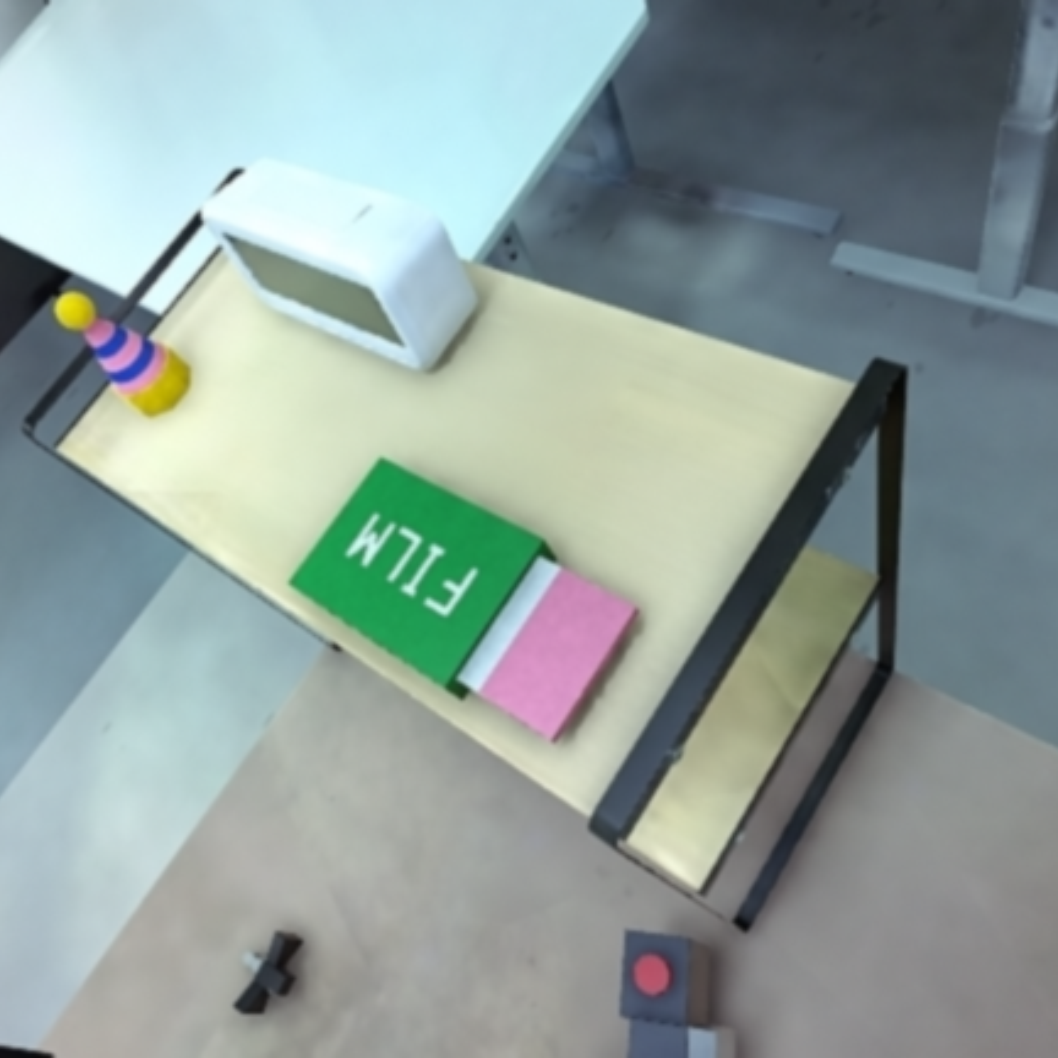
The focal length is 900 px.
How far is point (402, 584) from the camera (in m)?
0.37
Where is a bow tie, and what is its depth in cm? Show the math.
Pixel: (277, 980)
Opposite edges: (260, 1013), (276, 931)
Apparent size = √((276 − 260)² + (1013 − 931)²) = 84 px
Real size ≈ 6.1 cm
Depth = focal length × real size ÷ apparent size = 900 × 6.1 ÷ 84 = 65.4 cm
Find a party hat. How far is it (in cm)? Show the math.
Pixel: (135, 358)
Opposite edges: (66, 293), (176, 403)
Apparent size = √((176 − 66)² + (403 − 293)²) = 156 px
Real size ≈ 7.8 cm
Depth = focal length × real size ÷ apparent size = 900 × 7.8 ÷ 156 = 45.0 cm
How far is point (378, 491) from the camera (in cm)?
39.4
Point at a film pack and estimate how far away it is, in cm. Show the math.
Pixel: (407, 544)
Opposite edges: (374, 643), (468, 502)
Apparent size = √((468 − 374)² + (643 − 502)²) = 169 px
Real size ≈ 6.9 cm
Depth = focal length × real size ÷ apparent size = 900 × 6.9 ÷ 169 = 36.7 cm
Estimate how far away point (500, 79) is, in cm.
111.6
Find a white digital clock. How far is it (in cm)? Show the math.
Pixel: (270, 216)
Opposite edges: (210, 197), (472, 310)
Apparent size = √((472 − 210)² + (310 − 197)²) = 285 px
Real size ≈ 14.0 cm
Depth = focal length × real size ÷ apparent size = 900 × 14.0 ÷ 285 = 44.2 cm
